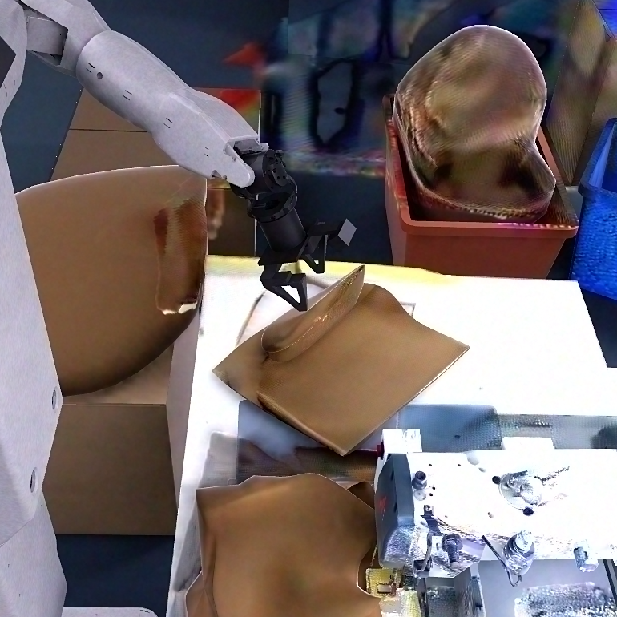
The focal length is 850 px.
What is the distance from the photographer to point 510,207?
2.644m

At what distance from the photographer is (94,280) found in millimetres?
1899

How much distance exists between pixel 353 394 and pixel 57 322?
28.20 inches

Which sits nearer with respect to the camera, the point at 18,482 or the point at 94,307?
the point at 18,482

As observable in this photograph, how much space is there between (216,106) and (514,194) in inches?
61.01

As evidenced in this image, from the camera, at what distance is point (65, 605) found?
208.4 cm

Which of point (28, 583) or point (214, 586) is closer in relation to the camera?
point (214, 586)

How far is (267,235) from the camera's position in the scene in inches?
49.40

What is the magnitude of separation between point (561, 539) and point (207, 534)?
17.70 inches

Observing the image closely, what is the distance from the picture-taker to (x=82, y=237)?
199.4 cm

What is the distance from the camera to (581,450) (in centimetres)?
112.7

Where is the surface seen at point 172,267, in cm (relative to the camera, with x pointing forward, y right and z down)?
(195.6, -31.1, -9.5)

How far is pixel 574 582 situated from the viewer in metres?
1.208

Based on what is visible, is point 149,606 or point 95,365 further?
point 149,606

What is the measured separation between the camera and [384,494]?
1107mm

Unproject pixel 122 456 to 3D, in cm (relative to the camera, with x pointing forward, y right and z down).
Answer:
(198.6, -43.1, 34.2)

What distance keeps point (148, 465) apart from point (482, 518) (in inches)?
44.73
